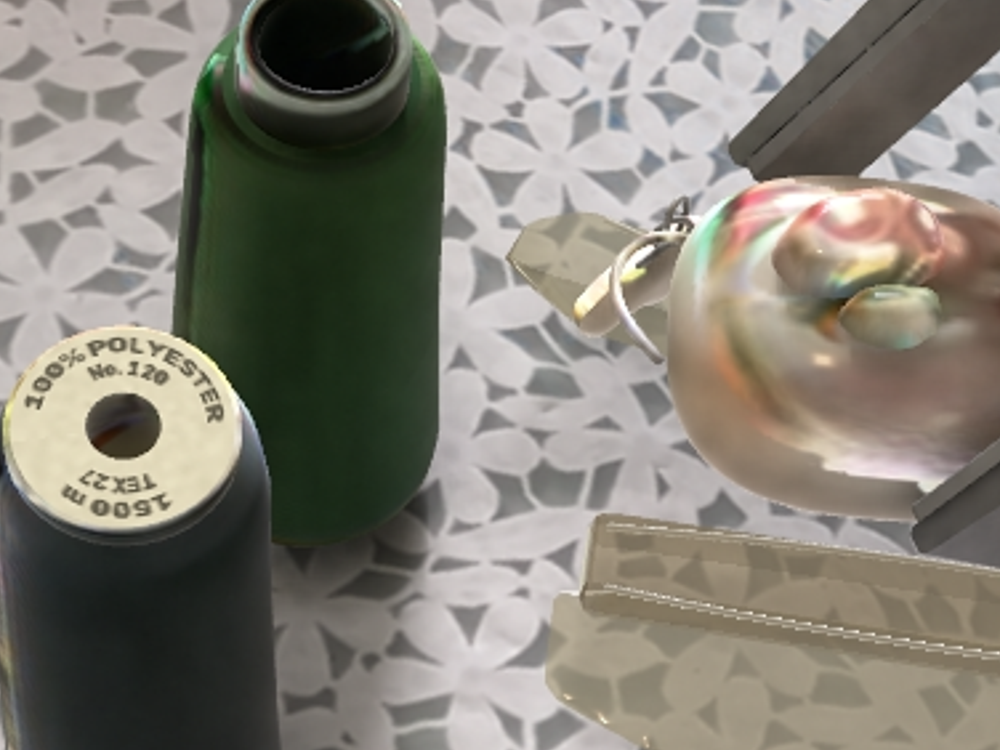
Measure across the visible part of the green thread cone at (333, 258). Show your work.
Physical span ≈ 4.1 cm
Edge pixels: (178, 254), (440, 261)
Apparent span = sqrt((440 - 178)^2 + (261 - 254)^2) = 262 px
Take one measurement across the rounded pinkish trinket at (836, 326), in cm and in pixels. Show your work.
Physical span ≈ 5.5 cm
Edge pixels: (702, 456), (972, 196)
Apparent span = sqrt((972 - 702)^2 + (456 - 196)^2) = 375 px
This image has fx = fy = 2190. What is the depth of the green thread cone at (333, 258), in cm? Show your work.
Distance from the camera = focal length * physical span / apparent span = 2190 * 4.1 / 262 = 34.3 cm
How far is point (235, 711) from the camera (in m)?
0.307
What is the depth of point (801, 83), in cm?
31.3
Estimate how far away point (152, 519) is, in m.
0.259
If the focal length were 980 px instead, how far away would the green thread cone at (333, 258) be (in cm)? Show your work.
Distance from the camera = focal length * physical span / apparent span = 980 * 4.1 / 262 = 15.3 cm
